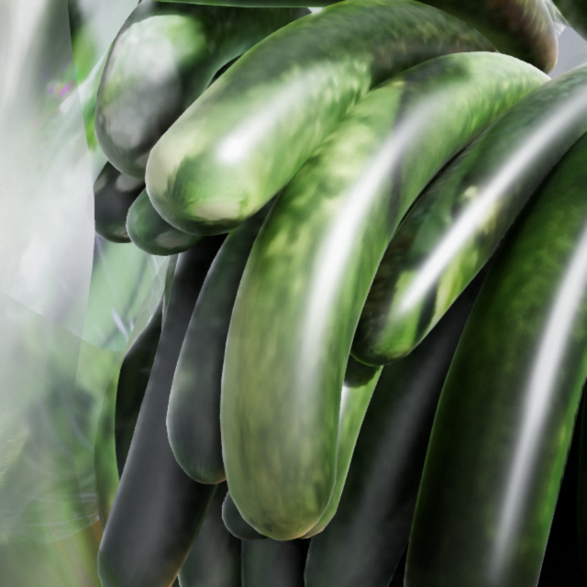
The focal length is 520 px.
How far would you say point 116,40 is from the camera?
0.177 metres

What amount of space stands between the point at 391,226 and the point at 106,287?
225mm

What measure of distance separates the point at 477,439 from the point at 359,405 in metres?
0.040

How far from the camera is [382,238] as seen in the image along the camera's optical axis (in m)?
0.148

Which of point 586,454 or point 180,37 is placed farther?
point 180,37

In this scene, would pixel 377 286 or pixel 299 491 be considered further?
pixel 377 286

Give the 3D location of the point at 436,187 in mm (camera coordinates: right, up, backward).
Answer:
(51, 38, -185)

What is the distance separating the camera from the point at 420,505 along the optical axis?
0.132 metres

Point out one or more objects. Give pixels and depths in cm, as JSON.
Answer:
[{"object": "green cucumber", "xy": [240, 150], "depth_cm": 12.8}]

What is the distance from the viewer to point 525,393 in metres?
0.136

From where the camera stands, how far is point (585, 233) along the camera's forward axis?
16.5 cm

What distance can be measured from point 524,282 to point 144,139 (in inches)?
4.80

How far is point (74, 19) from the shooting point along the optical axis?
0.175 m

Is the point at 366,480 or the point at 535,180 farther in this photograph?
the point at 535,180

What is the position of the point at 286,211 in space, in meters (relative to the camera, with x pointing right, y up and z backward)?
(-0.002, 0.022, -0.142)

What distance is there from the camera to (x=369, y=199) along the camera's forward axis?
14.5 centimetres

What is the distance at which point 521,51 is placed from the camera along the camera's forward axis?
1.049ft

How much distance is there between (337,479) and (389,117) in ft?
0.359
